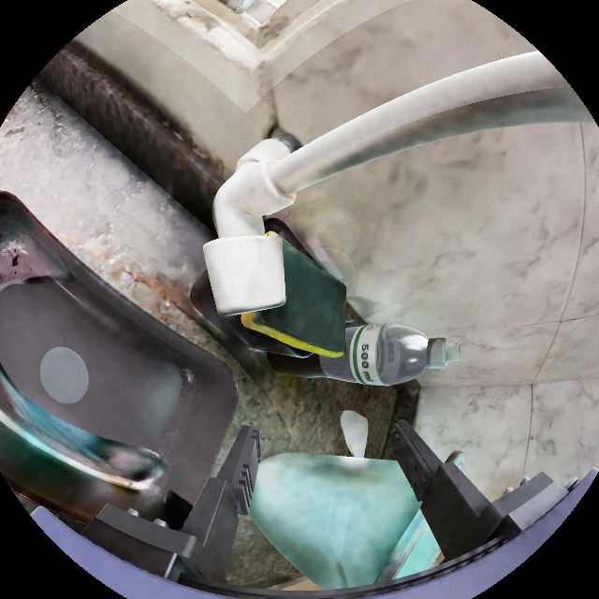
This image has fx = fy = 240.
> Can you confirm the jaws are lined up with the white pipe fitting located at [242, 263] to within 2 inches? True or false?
False
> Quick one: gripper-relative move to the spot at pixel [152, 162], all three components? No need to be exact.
Left 7 inches; up 8 inches; forward 5 inches
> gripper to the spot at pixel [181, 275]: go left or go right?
Left
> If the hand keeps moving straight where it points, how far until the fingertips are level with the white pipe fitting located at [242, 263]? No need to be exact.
Approximately 1 inch
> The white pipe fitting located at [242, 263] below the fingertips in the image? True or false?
False
